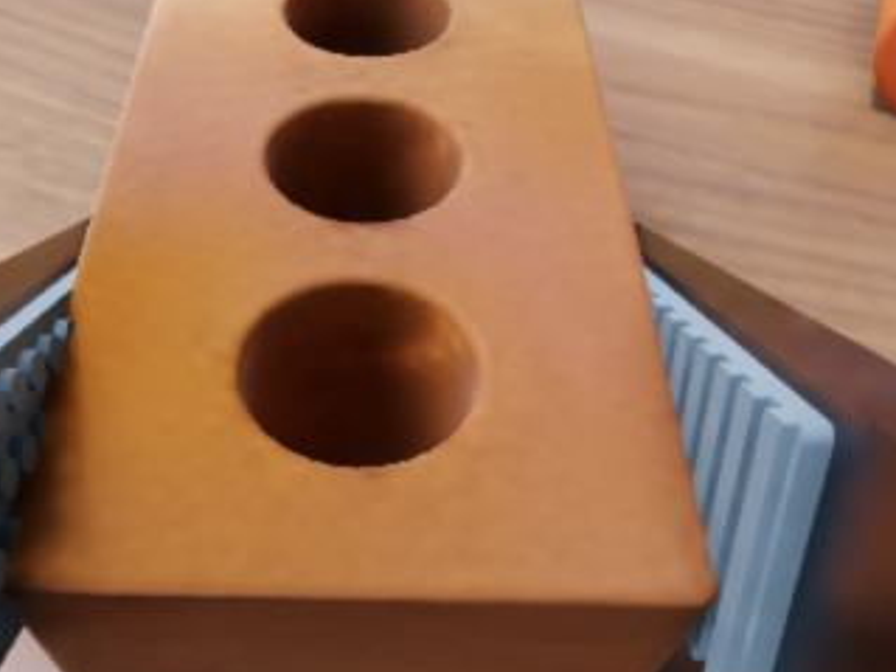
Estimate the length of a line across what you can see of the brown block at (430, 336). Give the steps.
Physical size ≈ 5.1 cm
Opposite edges: (73, 329), (656, 342)
Apparent size = √((656 − 73)² + (342 − 329)²) = 583 px
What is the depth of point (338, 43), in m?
0.121
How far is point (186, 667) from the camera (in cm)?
7.4
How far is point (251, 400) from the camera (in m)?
0.082
